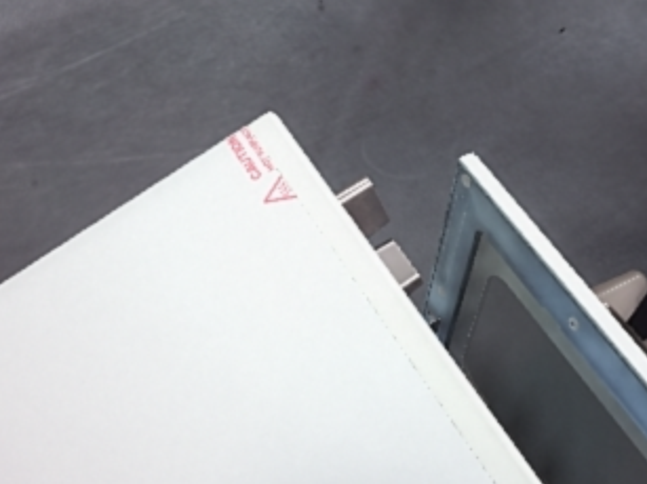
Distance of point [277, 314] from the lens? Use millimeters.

360

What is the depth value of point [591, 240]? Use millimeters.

553

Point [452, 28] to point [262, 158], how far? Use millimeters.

308

